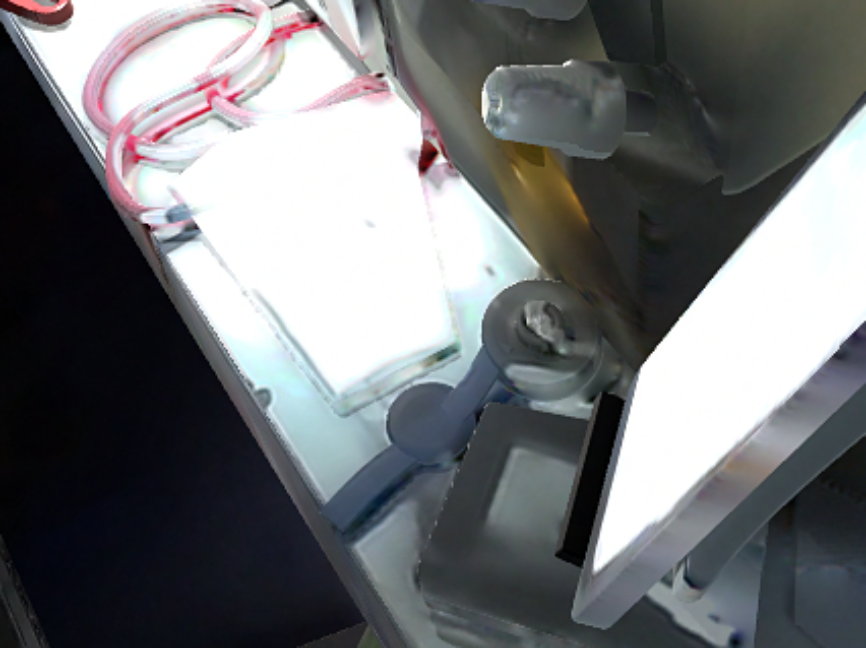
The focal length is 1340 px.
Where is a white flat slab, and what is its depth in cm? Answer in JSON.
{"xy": [352, 263], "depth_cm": 48.8}
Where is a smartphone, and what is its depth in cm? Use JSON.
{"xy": [673, 478], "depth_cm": 31.8}
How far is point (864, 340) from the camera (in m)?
0.25
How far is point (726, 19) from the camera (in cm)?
34.0
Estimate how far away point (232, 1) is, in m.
0.58
